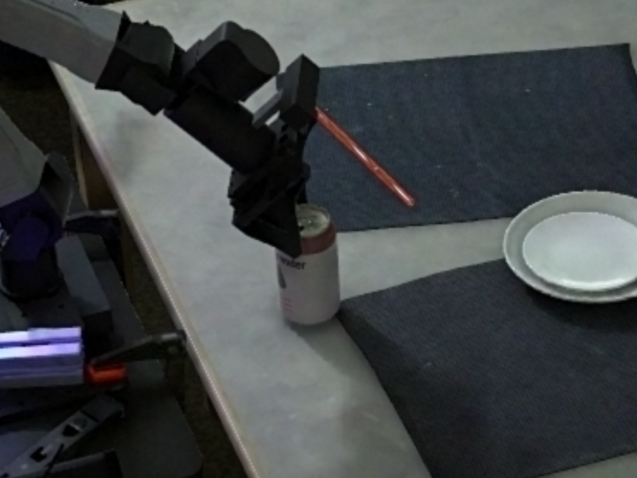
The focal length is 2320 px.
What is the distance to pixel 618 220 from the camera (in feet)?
8.390

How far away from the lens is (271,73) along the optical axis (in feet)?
7.499

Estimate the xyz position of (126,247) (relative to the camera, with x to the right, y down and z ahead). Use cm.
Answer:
(-25.9, 1.2, 314.1)

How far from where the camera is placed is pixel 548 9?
2946 millimetres

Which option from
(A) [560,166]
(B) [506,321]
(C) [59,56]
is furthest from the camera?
(A) [560,166]

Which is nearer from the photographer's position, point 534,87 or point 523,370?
point 523,370

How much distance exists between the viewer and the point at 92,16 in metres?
2.282

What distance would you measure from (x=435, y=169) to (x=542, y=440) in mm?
472

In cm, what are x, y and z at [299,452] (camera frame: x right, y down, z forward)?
(-1.9, 21.3, 231.1)

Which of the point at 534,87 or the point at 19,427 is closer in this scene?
the point at 19,427

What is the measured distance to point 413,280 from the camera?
2.518 meters

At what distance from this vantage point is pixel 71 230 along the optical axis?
102.89 inches

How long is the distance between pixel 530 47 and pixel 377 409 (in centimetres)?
69.4

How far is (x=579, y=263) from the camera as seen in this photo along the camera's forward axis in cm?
251.2

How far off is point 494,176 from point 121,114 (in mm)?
466

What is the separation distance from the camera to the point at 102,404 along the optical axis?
7.843 ft

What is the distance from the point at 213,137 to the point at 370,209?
0.346 meters
